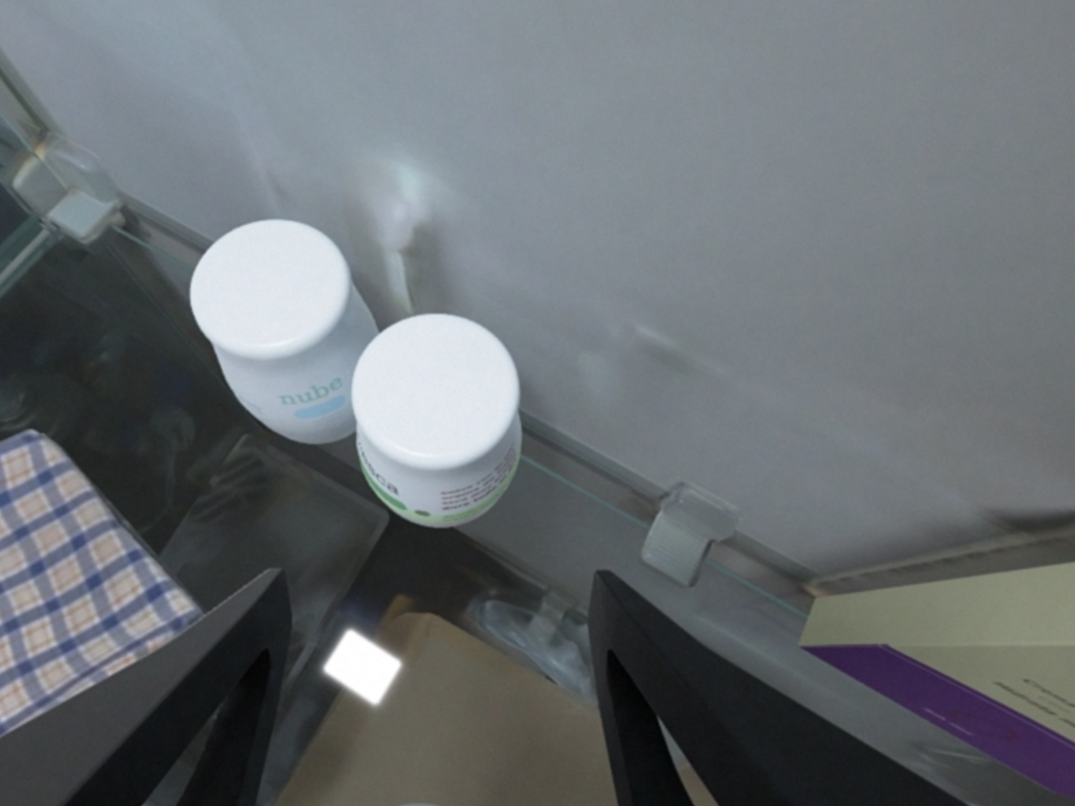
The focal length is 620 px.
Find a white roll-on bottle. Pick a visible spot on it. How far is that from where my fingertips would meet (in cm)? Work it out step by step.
Where the fingertips would meet: at (440, 595), depth ≈ 12.1 cm
White roll-on bottle: at (433, 439), depth ≈ 16.1 cm
Ahead = object depth - fingertip depth = 16.1 - 12.1 = 4.0 cm
Right of the fingertips ≈ -0.3 cm
Down from the fingertips ≈ -3.0 cm
Distance = √(ahead² + right² + down²) = √(4.0² + (-0.3)² + (-3.0)²) = 5.0 cm
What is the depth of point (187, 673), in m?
0.077
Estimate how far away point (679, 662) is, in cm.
8.1
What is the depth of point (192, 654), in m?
0.082
